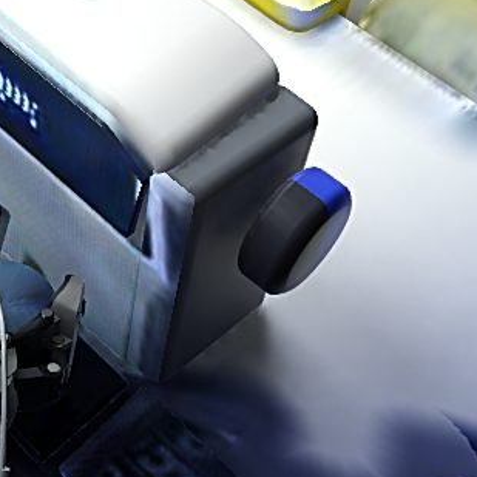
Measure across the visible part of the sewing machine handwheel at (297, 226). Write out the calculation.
Physical span: about 7.2 cm
Edges: (254, 284), (334, 177)
Apparent span = sqrt((334 - 254)^2 + (284 - 177)^2) = 134 px
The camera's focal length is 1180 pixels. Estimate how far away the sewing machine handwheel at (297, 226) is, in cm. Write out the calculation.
Distance from the camera = focal length * physical span / apparent span = 1180 * 7.2 / 134 = 63.4 cm
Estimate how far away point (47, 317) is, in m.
0.656
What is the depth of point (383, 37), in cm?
98.9
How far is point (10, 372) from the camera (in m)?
0.622
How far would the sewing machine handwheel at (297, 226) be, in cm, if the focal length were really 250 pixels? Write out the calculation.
Distance from the camera = focal length * physical span / apparent span = 250 * 7.2 / 134 = 13.4 cm
